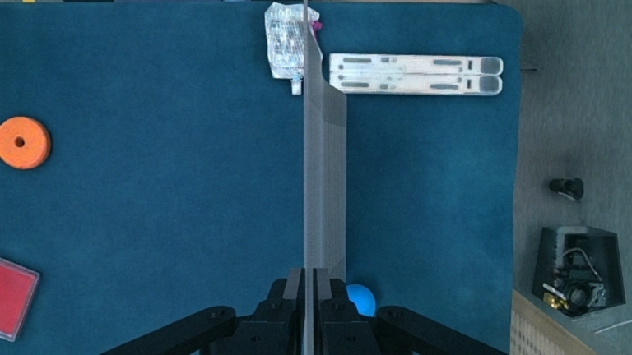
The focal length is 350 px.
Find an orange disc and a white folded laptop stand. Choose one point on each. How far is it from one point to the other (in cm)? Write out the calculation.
Orange disc: at (16, 159), depth ≈ 59.2 cm
White folded laptop stand: at (352, 66), depth ≈ 57.3 cm
Gap in the image plane ≈ 58.0 cm
Depth gap = 59.2 - 57.3 = 1.9 cm
Total distance = √(gap in the image plane² + depth gap²) = √(58.0² + 1.9²) = 58.0 cm
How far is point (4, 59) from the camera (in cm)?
59.6
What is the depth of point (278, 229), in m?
0.61
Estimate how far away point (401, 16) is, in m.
0.58
